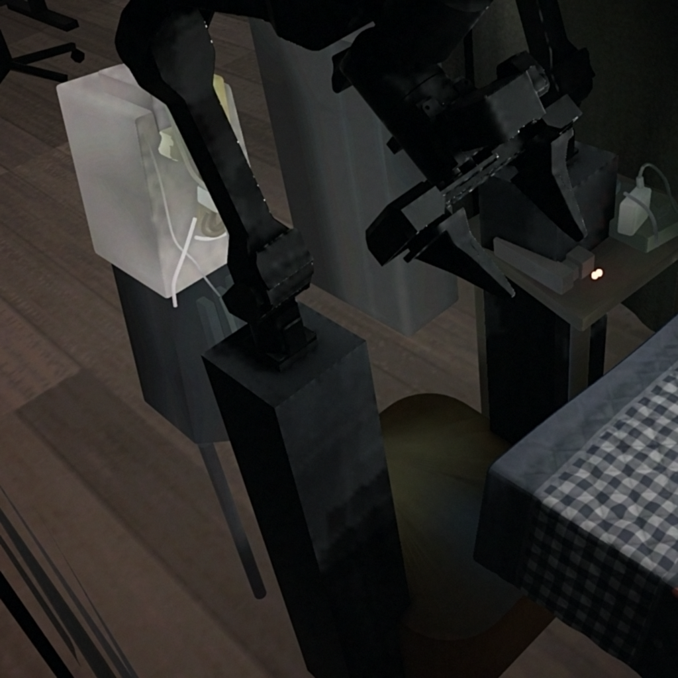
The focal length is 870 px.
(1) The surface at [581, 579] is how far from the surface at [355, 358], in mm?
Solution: 353
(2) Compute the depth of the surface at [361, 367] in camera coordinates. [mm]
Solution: 1026
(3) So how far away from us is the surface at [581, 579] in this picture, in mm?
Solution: 802
